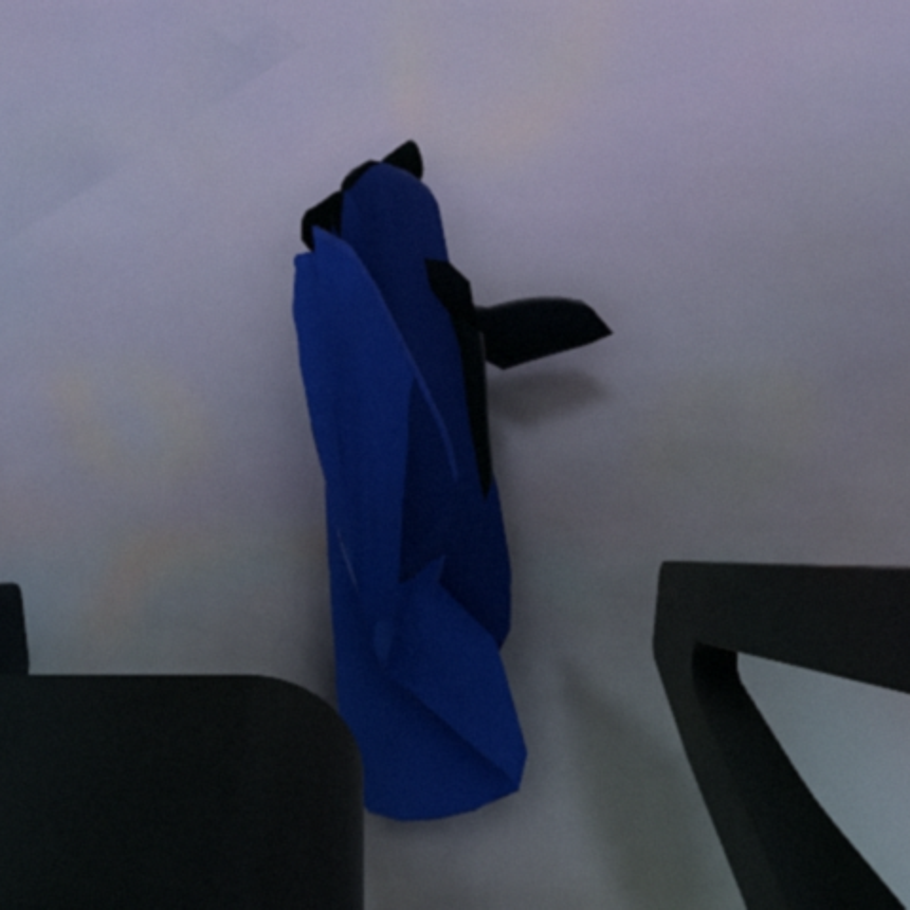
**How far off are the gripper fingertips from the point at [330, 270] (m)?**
0.081

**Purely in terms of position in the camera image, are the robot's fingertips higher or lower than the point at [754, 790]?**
higher

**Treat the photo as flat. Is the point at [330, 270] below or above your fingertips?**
above

